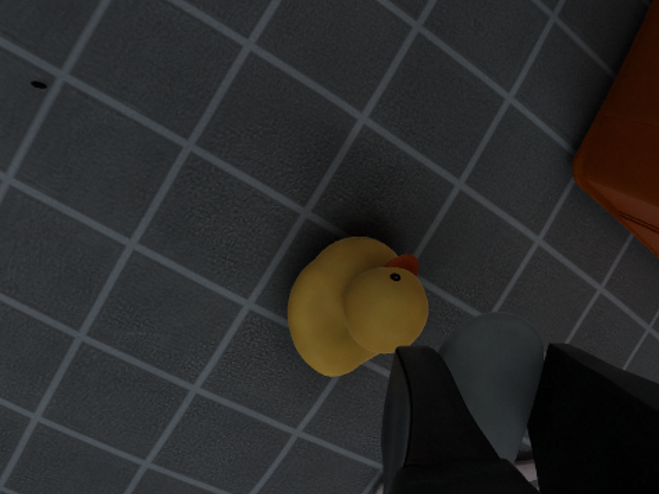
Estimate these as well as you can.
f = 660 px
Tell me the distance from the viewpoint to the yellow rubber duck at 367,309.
The camera is 0.204 meters from the yellow rubber duck at 367,309.
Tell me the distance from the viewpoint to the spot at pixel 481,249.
The camera is 0.258 meters from the spot at pixel 481,249.
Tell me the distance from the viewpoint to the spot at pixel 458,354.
The camera is 0.116 meters from the spot at pixel 458,354.
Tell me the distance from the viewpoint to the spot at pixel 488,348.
The camera is 0.116 meters from the spot at pixel 488,348.
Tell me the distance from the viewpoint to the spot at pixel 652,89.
The camera is 0.234 meters from the spot at pixel 652,89.
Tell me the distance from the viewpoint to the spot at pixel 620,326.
The camera is 0.299 meters from the spot at pixel 620,326.
